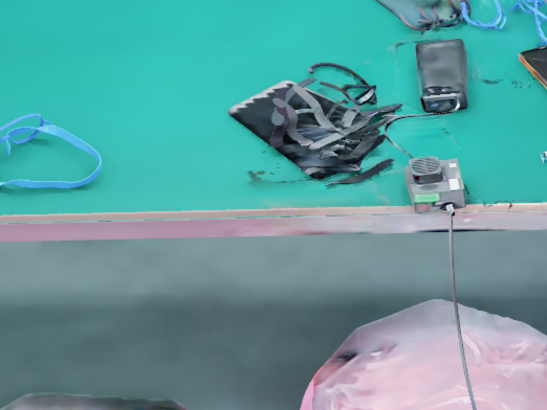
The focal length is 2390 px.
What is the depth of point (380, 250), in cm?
434.0
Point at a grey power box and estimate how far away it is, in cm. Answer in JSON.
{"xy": [443, 177], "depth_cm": 320.9}
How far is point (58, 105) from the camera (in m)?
3.505
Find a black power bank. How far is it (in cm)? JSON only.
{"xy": [446, 62], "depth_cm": 345.2}
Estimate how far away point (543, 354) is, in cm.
358.6
